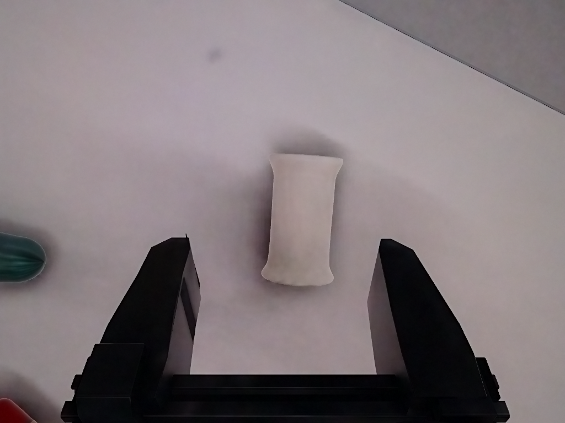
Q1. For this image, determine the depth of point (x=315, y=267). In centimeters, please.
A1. About 16.3 cm

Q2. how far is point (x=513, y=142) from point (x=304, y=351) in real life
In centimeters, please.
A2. About 13.0 cm

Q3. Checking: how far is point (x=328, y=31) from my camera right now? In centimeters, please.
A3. About 18.1 cm

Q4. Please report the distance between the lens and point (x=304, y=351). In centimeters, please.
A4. About 19.3 cm

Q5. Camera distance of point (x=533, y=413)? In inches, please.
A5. About 7.7 in

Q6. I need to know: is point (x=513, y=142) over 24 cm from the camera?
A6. No

